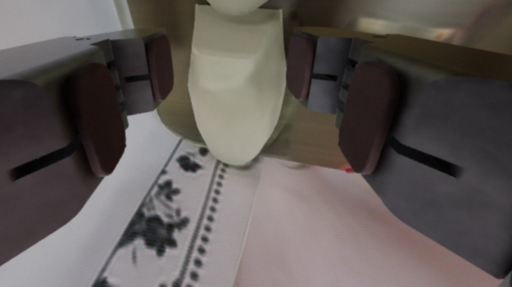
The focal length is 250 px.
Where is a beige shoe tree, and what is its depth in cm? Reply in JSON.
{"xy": [249, 105], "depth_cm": 16.0}
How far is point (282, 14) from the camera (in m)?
0.156
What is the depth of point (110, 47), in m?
0.090
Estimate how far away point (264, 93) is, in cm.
16.0
